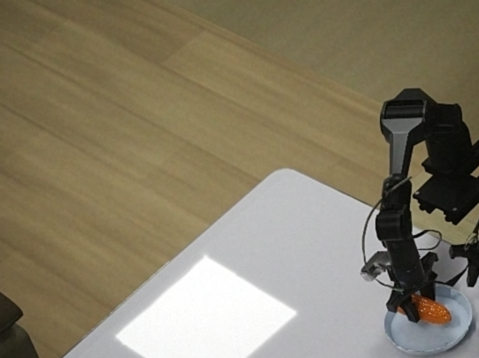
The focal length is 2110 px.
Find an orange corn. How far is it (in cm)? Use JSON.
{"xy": [431, 311], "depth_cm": 414.9}
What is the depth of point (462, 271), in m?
4.155
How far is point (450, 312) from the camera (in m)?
4.223
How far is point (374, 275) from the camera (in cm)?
413.1
